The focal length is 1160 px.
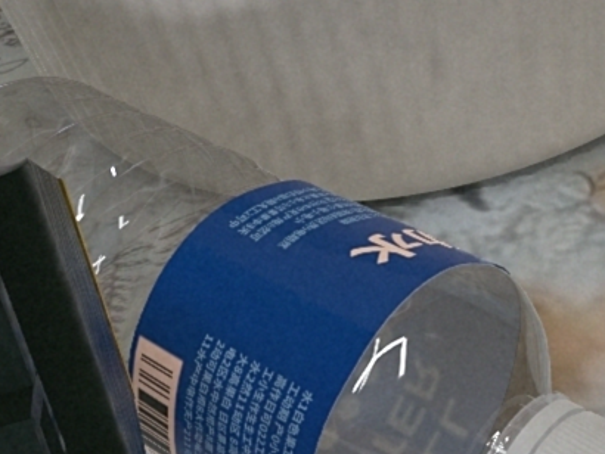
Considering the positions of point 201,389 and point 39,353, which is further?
point 201,389

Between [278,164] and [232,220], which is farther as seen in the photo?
[278,164]

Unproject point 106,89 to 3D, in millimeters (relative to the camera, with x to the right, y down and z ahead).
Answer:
(-47, -33, 284)

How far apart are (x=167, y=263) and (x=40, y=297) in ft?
0.23

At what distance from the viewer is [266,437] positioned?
0.600 feet

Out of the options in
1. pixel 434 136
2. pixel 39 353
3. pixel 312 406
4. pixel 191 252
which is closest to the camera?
pixel 39 353

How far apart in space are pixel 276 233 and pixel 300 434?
0.04 metres

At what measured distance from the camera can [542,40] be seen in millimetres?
250

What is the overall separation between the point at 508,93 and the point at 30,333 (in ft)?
0.51

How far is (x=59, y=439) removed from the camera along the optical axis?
0.415 feet

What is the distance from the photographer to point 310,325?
18.4cm

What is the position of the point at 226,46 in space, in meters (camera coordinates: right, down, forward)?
(-0.016, -0.039, 0.252)

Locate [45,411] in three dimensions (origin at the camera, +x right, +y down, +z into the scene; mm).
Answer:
(-28, 20, 125)

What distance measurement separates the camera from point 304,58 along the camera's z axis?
24.9 centimetres

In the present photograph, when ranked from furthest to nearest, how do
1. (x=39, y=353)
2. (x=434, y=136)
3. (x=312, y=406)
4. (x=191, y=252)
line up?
(x=434, y=136)
(x=191, y=252)
(x=312, y=406)
(x=39, y=353)

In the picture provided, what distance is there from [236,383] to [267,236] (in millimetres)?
27

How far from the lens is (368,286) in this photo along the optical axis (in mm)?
185

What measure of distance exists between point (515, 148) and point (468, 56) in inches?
1.26

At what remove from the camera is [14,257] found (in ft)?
0.42

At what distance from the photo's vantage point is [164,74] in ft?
0.87

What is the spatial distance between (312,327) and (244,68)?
0.09 m

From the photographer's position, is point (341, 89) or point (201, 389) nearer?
point (201, 389)

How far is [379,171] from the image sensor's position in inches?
10.76
